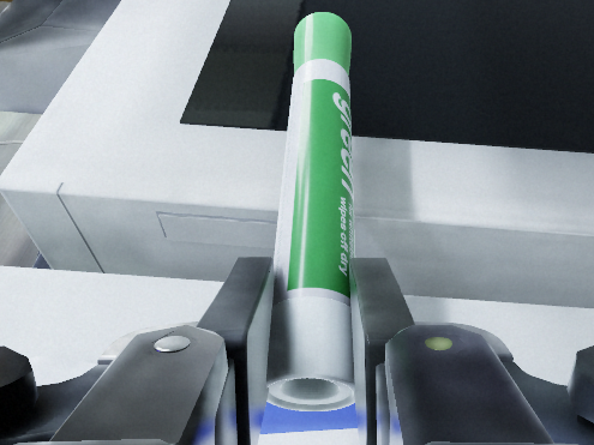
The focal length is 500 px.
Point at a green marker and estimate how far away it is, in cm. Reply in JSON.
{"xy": [319, 257], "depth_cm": 9.6}
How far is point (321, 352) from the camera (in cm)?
8.4
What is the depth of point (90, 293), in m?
0.155
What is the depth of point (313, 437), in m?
0.128
